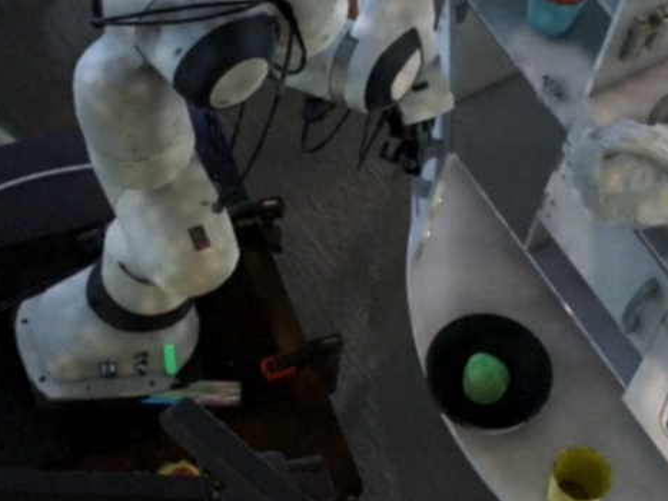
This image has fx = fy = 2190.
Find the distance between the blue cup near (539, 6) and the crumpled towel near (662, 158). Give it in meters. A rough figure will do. 0.3 meters.
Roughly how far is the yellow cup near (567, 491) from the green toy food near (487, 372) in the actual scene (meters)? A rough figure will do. 0.2 meters.
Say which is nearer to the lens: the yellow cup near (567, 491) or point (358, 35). Point (358, 35).
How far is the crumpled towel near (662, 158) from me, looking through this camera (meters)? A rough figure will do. 2.5 meters.
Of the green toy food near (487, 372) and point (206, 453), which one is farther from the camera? The green toy food near (487, 372).
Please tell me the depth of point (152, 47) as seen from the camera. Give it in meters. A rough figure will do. 2.1 meters.
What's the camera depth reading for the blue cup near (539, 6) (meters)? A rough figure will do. 2.7 meters.
